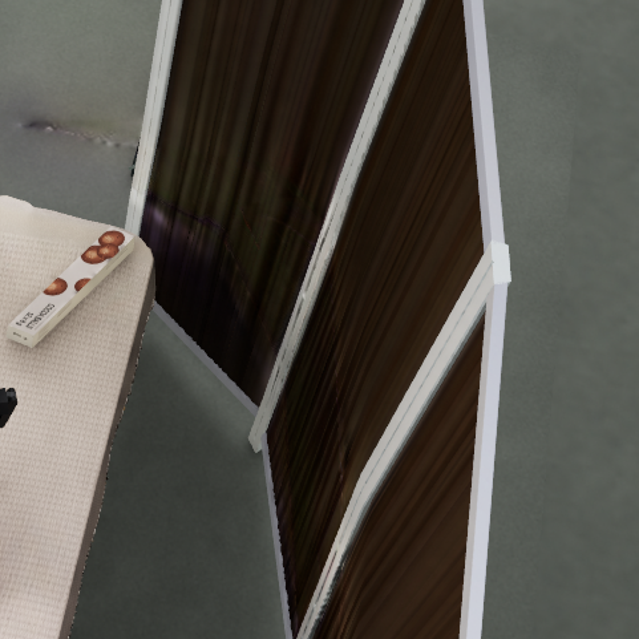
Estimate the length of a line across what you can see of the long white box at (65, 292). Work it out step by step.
True span: about 25.9 cm
Edges: (14, 341), (127, 233)
Apparent span = sqrt((127 - 14)^2 + (341 - 233)^2) = 156 px
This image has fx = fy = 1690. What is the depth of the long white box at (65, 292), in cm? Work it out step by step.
Distance = focal length * true span / apparent span = 1690 * 25.9 / 156 = 280.6 cm
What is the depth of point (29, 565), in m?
2.576
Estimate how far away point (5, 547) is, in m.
2.582
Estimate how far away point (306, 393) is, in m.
2.932
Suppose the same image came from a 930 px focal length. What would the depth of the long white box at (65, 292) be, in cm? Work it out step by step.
Distance = focal length * true span / apparent span = 930 * 25.9 / 156 = 154.4 cm
